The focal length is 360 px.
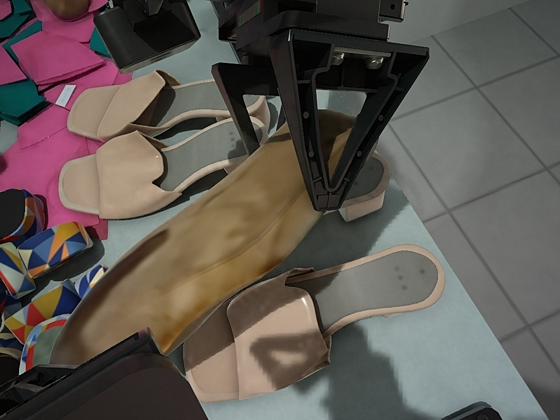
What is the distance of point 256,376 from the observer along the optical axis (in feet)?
0.971

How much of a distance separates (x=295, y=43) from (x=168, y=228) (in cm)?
12.9

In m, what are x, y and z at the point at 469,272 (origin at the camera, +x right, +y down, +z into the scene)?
(0.587, 0.192, 1.114)

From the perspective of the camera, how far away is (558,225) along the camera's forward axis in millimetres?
1170

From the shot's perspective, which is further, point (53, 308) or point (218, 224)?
point (53, 308)

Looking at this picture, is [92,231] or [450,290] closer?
[450,290]

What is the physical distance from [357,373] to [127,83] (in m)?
0.417

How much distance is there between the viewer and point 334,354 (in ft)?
1.089

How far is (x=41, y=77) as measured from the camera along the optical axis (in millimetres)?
455

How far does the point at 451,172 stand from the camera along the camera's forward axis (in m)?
1.260

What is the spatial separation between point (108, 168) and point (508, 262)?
117.8 centimetres

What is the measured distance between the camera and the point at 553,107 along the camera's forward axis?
1.365 meters

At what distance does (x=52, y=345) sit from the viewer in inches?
11.23

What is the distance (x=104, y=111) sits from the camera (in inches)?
17.42

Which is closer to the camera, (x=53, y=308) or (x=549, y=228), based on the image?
(x=53, y=308)

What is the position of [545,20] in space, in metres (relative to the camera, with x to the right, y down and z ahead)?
(1.148, -0.820, 1.557)

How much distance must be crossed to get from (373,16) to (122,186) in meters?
0.319
